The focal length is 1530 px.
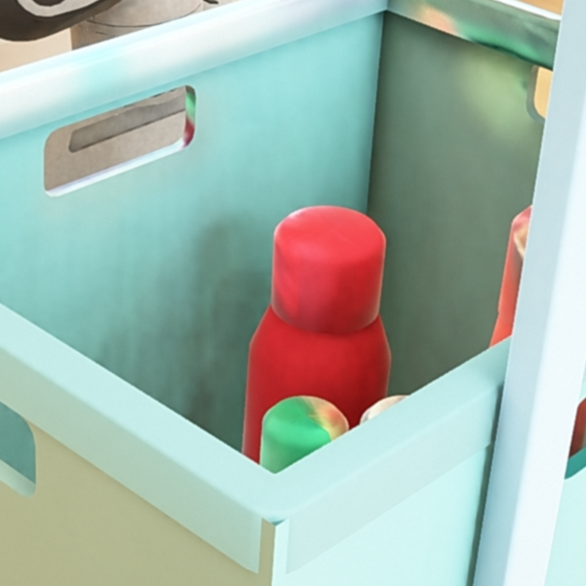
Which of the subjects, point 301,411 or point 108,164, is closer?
point 301,411

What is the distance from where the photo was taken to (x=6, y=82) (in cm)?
65.0

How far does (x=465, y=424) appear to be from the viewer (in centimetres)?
46.7

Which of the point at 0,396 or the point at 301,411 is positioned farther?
the point at 301,411

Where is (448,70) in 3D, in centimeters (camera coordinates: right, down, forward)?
(8.2, -11.7, 80.9)

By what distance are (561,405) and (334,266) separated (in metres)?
0.24

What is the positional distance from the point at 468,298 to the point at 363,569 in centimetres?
41.3

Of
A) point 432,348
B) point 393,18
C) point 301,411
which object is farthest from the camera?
point 432,348

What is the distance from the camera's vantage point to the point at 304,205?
0.84 m

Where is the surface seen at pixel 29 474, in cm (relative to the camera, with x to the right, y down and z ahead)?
(-13.2, 9.1, 76.6)

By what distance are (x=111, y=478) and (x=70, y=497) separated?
1.07 inches

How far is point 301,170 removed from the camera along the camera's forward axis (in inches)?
32.65

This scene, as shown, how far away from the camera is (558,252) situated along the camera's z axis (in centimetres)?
43.7

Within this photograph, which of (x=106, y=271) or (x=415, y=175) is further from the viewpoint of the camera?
(x=415, y=175)

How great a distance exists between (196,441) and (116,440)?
2.7 cm

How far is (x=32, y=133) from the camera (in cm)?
67.8

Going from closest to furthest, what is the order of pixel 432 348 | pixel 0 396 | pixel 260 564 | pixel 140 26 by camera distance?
pixel 260 564, pixel 0 396, pixel 432 348, pixel 140 26

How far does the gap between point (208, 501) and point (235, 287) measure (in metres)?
0.40

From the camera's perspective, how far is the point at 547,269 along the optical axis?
44.2 cm

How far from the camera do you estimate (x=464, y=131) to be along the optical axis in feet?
2.67

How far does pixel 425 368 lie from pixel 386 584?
1.419 ft

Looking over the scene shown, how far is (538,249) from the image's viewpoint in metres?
0.44

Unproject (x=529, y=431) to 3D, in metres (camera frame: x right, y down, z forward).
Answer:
(0.072, 0.042, 0.469)
